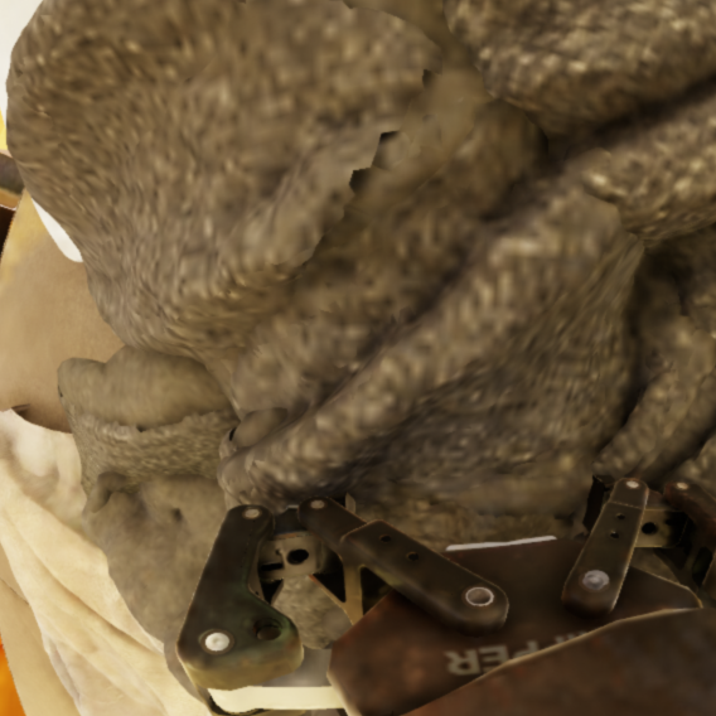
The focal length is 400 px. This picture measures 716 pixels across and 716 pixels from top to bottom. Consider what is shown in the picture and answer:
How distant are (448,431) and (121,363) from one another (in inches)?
5.62

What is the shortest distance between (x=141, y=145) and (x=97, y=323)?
24.5 cm

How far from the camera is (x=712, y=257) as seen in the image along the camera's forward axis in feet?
0.278

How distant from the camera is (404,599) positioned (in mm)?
72

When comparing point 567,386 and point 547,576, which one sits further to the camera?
point 567,386

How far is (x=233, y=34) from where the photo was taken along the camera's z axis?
0.180 ft

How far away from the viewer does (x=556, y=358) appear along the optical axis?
9.6 cm

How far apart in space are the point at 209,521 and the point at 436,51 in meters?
0.221

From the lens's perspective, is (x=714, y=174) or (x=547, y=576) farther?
(x=547, y=576)

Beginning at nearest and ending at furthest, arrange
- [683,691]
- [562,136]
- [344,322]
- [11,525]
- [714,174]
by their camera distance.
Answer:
[683,691] → [714,174] → [562,136] → [344,322] → [11,525]

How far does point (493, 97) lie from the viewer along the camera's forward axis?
5.9cm

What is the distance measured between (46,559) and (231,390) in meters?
0.268

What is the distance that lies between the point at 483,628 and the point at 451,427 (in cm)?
5.5

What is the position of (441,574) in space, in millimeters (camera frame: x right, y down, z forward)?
(16, 44, 71)

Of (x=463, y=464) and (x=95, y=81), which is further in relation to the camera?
(x=463, y=464)

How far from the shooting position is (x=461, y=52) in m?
0.058

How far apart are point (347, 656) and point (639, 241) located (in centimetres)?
10.8

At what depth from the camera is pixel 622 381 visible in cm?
11.7

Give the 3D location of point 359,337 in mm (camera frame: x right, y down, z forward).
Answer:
(0, -5, 102)

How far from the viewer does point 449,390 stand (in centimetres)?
8.7

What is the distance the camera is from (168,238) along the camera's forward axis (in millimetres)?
95

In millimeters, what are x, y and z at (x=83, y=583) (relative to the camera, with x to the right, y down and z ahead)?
(-218, 169, 224)

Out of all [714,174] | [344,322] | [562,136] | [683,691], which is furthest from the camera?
[344,322]
